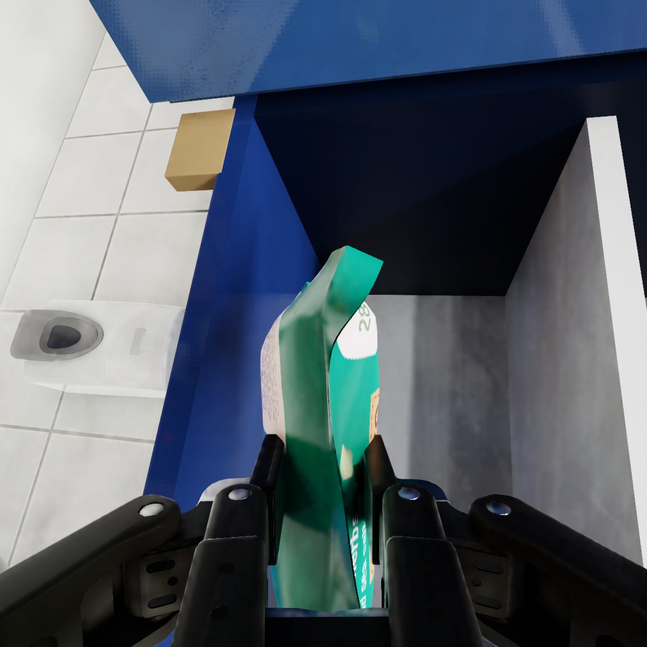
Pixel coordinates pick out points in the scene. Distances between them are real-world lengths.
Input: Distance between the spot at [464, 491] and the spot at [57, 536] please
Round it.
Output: Around 22 inches.
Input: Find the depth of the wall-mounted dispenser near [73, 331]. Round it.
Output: Around 23 inches.
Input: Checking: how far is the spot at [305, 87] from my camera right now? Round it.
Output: Around 12 inches.
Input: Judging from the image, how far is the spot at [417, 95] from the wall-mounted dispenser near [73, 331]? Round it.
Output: Around 21 inches.
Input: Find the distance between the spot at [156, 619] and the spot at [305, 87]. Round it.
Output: Around 13 inches.
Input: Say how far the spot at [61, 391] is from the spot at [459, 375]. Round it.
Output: Around 25 inches.
